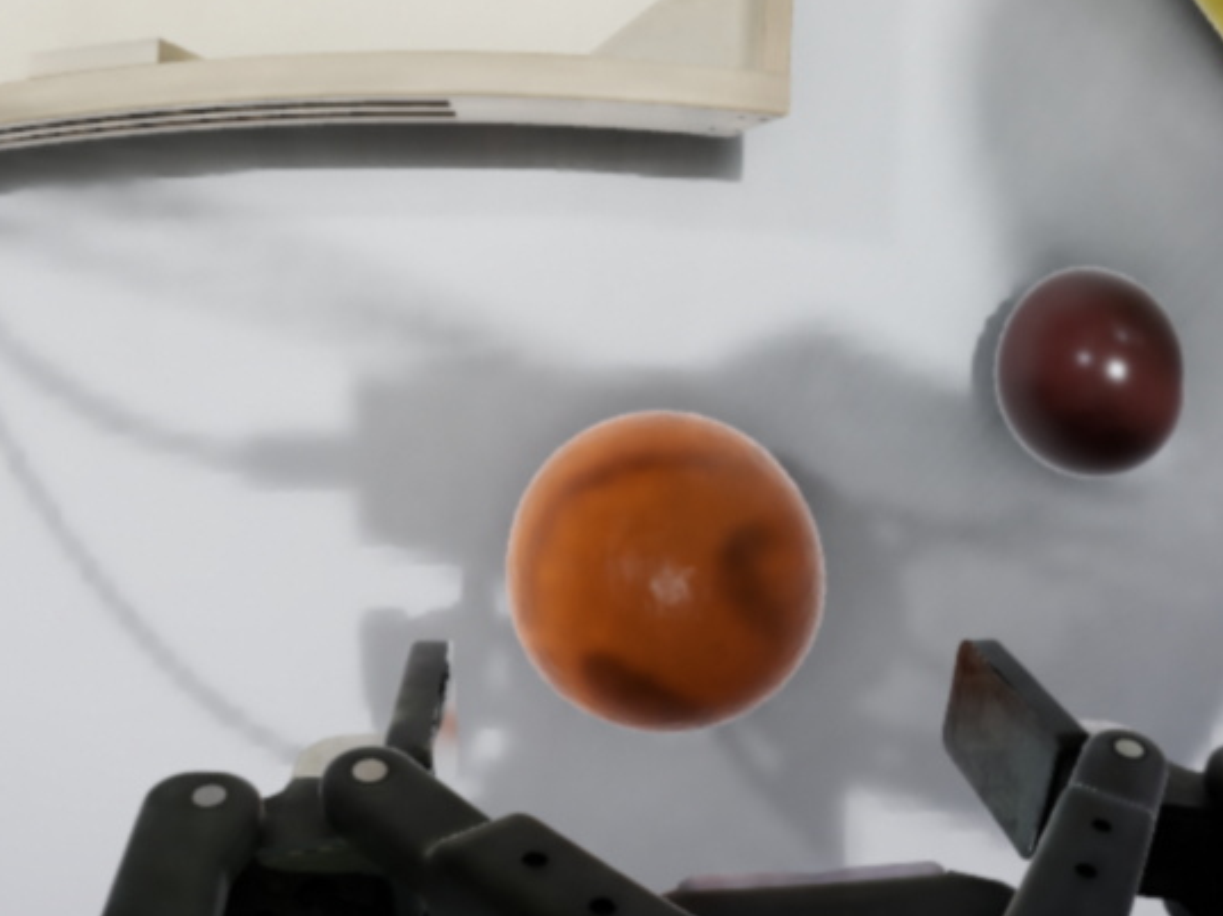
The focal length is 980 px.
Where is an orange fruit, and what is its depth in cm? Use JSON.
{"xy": [686, 545], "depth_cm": 18.6}
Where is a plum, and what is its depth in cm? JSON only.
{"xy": [1060, 338], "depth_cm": 20.6}
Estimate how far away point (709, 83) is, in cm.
16.7
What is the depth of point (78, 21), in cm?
19.2
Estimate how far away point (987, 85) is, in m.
0.218
